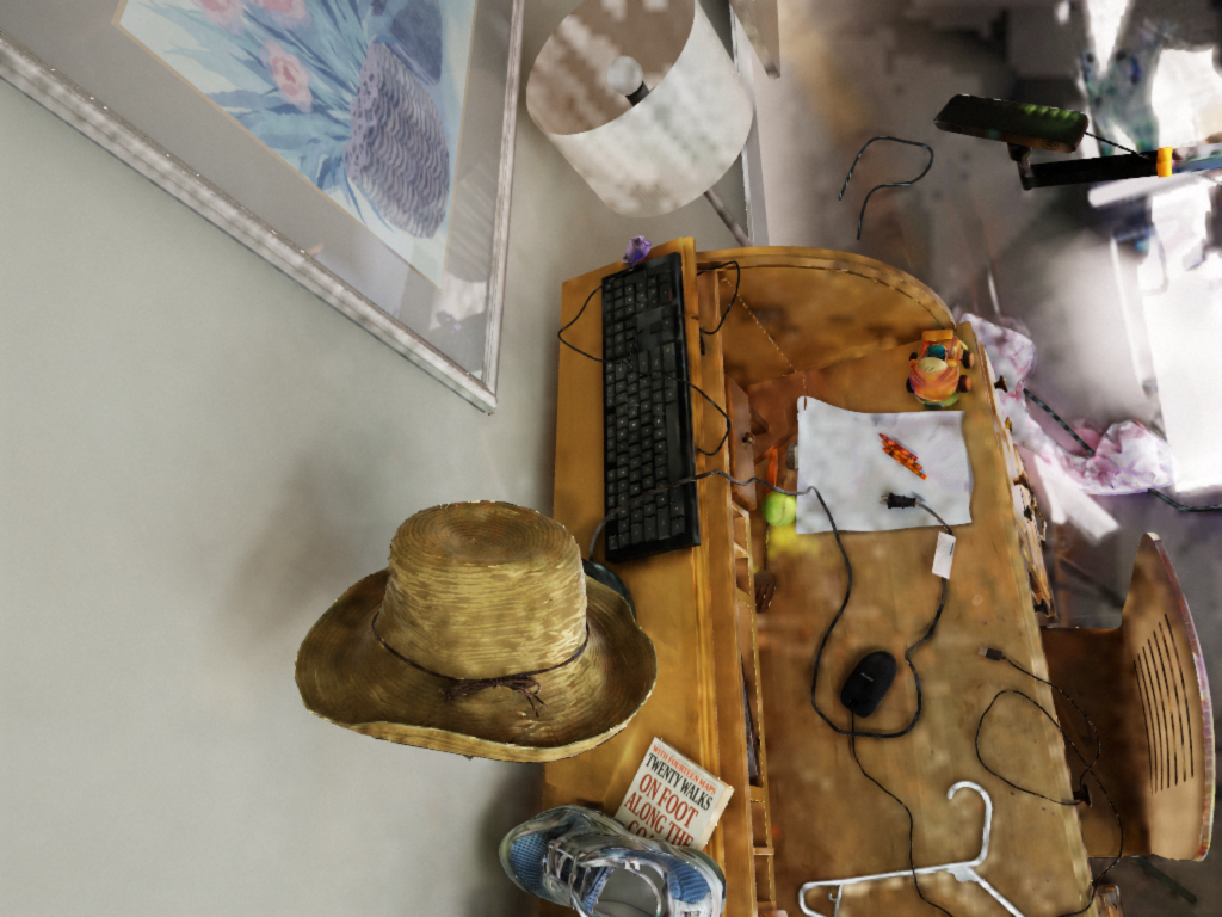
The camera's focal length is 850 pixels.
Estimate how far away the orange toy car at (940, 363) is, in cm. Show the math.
Physical span ≈ 12.9 cm
Opposite edges: (934, 408), (945, 329)
Apparent span = √((945 − 934)² + (408 − 329)²) = 80 px
Depth = focal length × physical span / apparent span = 850 × 12.9 / 80 = 137.1 cm
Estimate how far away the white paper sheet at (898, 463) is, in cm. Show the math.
Physical span ≈ 27.3 cm
Opposite edges: (798, 463), (970, 463)
Apparent span = 970 − 798 = 172 px
Depth = focal length × physical span / apparent span = 850 × 27.3 / 172 = 134.9 cm
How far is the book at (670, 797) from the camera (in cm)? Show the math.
Physical span ≈ 10.8 cm
Opposite edges: (633, 779), (718, 821)
Apparent span = √((718 − 633)² + (821 − 779)²) = 95 px
Depth = focal length × physical span / apparent span = 850 × 10.8 / 95 = 96.6 cm
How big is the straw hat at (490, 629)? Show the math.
Physical span ≈ 31.2 cm
Opposite edges: (334, 601), (657, 659)
Apparent span = √((657 − 334)² + (659 − 601)²) = 328 px
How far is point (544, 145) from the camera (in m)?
1.535
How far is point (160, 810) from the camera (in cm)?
68.9
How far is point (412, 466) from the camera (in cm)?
104.0
